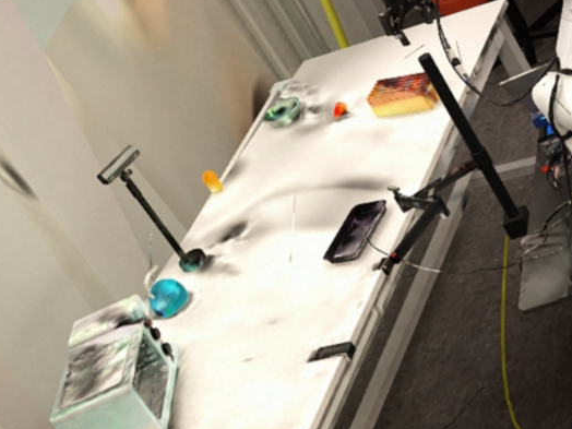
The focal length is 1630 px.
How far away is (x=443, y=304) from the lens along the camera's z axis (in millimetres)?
5471

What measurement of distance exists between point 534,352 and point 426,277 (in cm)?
45.4

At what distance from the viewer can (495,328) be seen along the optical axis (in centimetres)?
520.6

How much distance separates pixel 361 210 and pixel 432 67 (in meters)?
0.690

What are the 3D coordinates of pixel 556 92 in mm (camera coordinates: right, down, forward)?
(609, -276, 3673)

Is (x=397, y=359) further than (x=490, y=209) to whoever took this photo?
No

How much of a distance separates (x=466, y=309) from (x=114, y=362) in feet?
5.195

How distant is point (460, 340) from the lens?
525.5 cm

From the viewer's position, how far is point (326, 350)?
4082 millimetres

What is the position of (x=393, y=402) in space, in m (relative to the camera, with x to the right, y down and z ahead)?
(0.342, 0.597, 5.175)

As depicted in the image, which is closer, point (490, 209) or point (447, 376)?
point (447, 376)

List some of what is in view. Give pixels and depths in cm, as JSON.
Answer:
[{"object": "rectangular block", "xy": [407, 85], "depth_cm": 487.7}, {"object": "black tray", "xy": [345, 251], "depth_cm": 443.3}, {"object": "toaster oven", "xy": [94, 424], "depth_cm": 411.6}, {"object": "blue kettle", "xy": [159, 297], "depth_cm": 465.3}, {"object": "green oval container", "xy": [285, 116], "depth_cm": 527.3}]

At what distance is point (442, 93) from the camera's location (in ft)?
13.138

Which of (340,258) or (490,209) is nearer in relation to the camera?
(340,258)

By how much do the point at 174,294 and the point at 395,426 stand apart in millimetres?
890

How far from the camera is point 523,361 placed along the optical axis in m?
4.988

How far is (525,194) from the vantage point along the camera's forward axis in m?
5.749

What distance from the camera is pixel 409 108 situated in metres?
4.884
